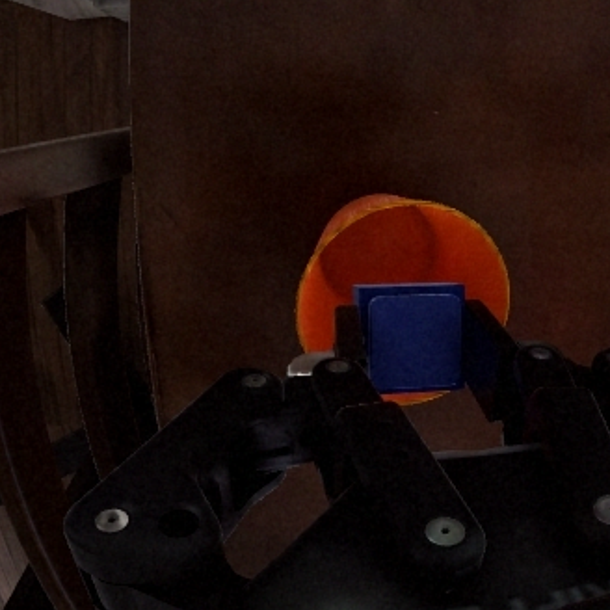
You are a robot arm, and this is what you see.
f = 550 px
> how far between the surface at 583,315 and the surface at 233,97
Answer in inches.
Approx. 8.6 in
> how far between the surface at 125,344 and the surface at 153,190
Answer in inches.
Approx. 36.6 in
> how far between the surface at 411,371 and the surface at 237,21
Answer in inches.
Approx. 7.0 in
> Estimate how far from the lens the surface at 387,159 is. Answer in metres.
Approx. 0.253 m
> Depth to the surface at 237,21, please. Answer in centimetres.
Approx. 23.1 cm
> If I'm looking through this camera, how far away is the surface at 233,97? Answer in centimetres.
Approx. 24.3 cm
